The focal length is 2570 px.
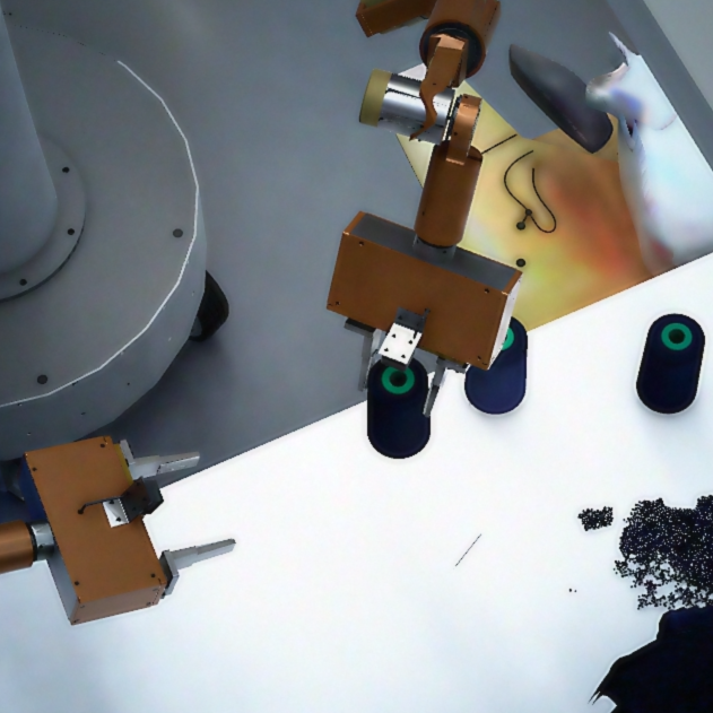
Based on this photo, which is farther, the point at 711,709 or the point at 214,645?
the point at 214,645

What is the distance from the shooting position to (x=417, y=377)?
230.2cm

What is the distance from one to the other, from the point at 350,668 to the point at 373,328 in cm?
36.3

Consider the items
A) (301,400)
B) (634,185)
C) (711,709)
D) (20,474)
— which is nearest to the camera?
(711,709)

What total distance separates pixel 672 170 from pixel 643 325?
0.556 ft

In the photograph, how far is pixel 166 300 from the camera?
3049 mm

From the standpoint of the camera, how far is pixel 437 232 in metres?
2.199

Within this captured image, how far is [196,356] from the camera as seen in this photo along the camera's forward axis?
3.392 meters

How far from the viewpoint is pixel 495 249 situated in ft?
9.197

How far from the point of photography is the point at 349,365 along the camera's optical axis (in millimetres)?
3382

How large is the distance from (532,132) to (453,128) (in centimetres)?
141.3

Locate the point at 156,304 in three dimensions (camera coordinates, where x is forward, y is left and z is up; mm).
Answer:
(3047, 237, 62)

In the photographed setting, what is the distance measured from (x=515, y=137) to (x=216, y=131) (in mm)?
779

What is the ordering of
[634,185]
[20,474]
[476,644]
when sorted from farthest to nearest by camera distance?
[634,185] > [476,644] > [20,474]

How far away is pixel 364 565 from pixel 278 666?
13.1 centimetres

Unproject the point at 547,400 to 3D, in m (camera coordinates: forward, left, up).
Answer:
(2.576, -0.191, -0.044)

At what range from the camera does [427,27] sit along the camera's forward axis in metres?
2.261

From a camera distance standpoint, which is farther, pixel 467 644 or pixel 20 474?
pixel 467 644

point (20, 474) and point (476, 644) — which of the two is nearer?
point (20, 474)

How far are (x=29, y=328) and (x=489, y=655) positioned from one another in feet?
2.749

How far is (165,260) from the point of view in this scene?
10.084 ft

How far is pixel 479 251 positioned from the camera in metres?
2.802

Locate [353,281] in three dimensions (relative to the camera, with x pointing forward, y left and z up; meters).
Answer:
(2.256, 0.003, 0.065)
